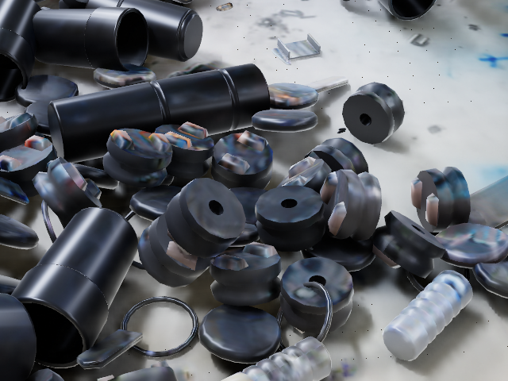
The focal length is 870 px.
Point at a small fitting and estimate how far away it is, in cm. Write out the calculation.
Pixel: (419, 248)
Edge pixels: (377, 227), (434, 266)
Size in pixels = √((434 - 377)² + (266 - 227)²) = 69 px
Physical size ≈ 2.0 cm
Distance = focal length × physical size / size in pixels = 870 × 2.0 / 69 = 25.2 cm
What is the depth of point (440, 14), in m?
0.400
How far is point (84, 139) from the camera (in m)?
0.287
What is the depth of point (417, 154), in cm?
31.6
